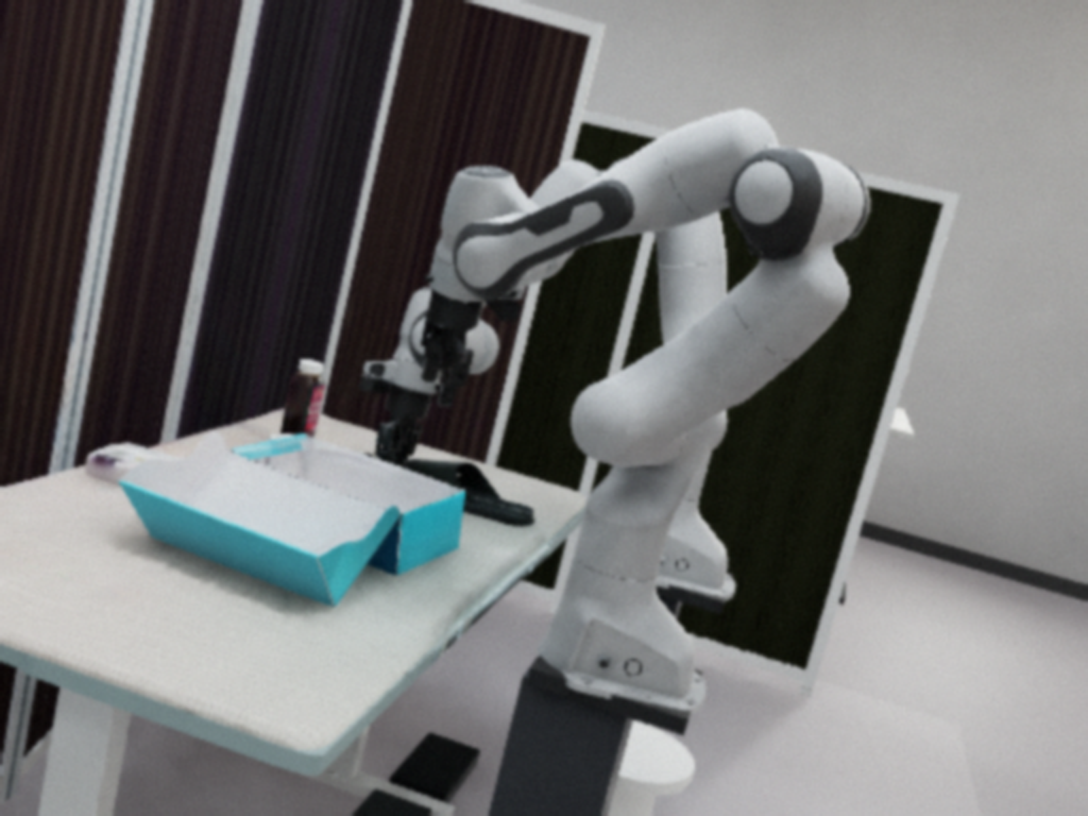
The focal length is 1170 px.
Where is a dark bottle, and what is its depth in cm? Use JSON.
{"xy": [304, 383], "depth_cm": 223.9}
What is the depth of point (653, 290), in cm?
360.2
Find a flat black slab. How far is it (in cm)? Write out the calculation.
Position in the image: (443, 757)
Opposite edges: (408, 756), (467, 778)
Size in the image = sqrt((467 - 408)^2 + (778 - 756)^2) = 63 px
True size ≈ 14.1 cm
Distance from the camera = focal length * true size / size in the image = 1170 * 14.1 / 63 = 261.9 cm
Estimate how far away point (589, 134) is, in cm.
359.3
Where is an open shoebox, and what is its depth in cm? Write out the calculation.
Position in the image: (336, 515)
Opposite edges: (152, 459), (432, 560)
Size in the image = sqrt((432 - 152)^2 + (560 - 459)^2) = 298 px
True size ≈ 43.6 cm
Distance from the camera = focal length * true size / size in the image = 1170 * 43.6 / 298 = 171.2 cm
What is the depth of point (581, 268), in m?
3.65
